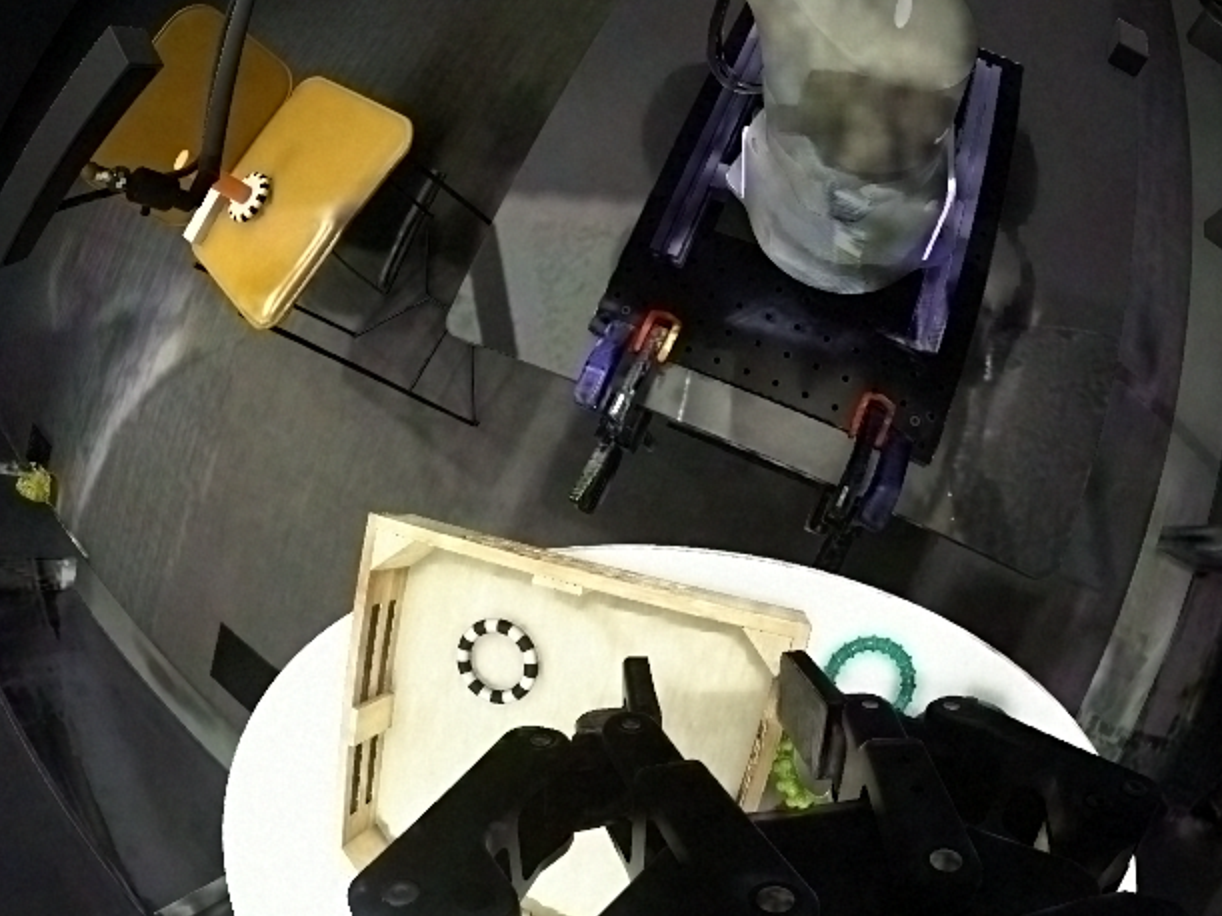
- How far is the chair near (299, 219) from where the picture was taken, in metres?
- I'd say 0.873 m.
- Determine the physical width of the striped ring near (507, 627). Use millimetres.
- It's about 59 mm across.
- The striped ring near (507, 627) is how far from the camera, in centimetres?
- Maybe 38.8 cm.
